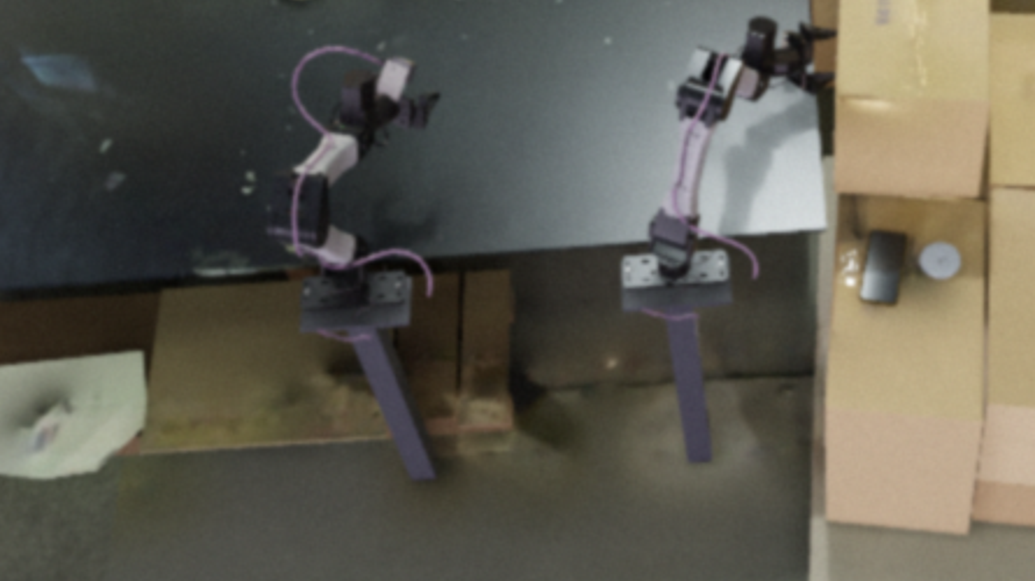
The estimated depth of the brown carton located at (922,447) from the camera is 3.7 m.
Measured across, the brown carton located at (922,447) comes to 0.3 m.
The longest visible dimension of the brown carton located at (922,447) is 0.7 m.
